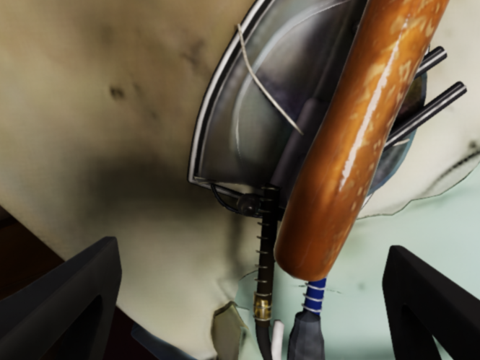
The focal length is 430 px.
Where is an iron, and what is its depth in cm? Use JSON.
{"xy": [287, 97], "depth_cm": 23.2}
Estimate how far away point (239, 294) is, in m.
0.33
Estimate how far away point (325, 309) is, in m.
0.33
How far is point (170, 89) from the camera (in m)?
0.28
